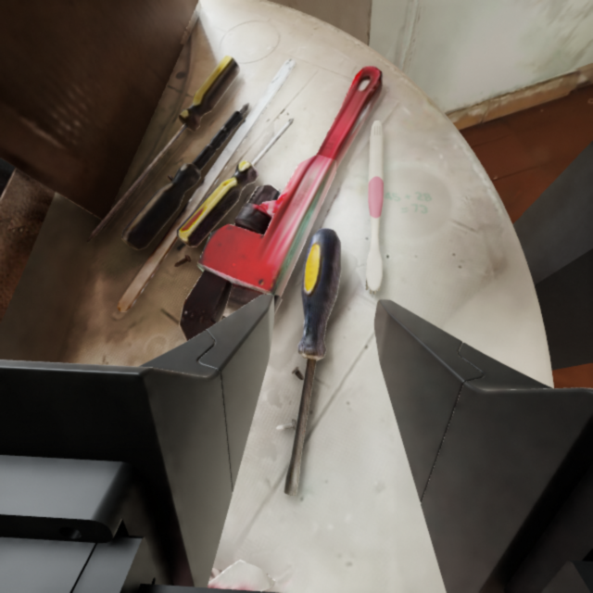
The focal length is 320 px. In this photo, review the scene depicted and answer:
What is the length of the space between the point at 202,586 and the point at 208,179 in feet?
0.948

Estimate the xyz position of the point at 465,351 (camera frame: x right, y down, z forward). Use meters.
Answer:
(0.037, 0.012, 0.070)

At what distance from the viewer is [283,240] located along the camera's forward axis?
9.34 inches

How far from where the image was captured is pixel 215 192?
0.263 meters

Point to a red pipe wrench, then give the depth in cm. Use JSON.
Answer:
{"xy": [227, 254], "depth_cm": 23.8}

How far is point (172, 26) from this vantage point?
1.112 feet

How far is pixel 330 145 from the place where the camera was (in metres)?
0.269

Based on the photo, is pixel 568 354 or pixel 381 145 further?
pixel 568 354

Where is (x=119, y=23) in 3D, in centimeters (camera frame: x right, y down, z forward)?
(-15.1, -23.3, 27.4)

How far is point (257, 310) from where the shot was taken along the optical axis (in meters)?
0.090

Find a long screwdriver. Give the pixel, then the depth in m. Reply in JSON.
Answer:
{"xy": [228, 73], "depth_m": 0.317}

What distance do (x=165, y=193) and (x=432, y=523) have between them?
0.278m

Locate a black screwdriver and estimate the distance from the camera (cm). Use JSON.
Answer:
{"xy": [138, 231], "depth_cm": 25.8}

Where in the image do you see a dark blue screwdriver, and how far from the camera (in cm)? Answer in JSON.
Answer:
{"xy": [323, 241], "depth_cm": 23.0}

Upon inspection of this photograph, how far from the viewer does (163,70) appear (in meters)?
0.335

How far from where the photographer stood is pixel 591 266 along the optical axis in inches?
10.05

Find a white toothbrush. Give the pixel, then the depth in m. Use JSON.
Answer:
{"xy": [375, 191], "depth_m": 0.255}

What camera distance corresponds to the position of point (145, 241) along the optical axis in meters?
0.263

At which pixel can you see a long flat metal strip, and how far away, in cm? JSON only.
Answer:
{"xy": [195, 201], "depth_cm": 28.6}

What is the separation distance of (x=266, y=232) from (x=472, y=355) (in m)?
0.192

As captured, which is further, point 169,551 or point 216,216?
point 216,216

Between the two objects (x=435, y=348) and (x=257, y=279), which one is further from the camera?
(x=257, y=279)

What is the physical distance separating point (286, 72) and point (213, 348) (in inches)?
13.91
